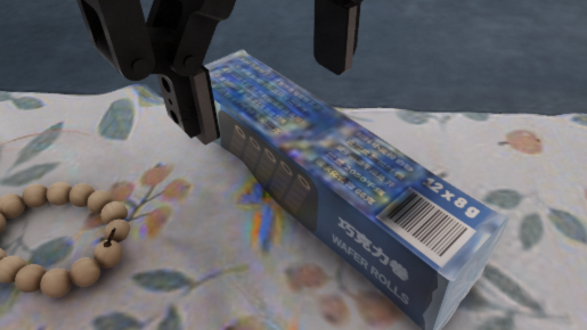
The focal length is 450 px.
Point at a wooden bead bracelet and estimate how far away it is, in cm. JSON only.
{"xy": [50, 283], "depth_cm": 22.9}
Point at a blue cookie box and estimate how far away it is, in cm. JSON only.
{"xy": [413, 216], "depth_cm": 21.2}
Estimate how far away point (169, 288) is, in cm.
23.9
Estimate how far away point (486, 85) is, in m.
0.376
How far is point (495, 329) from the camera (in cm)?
22.5
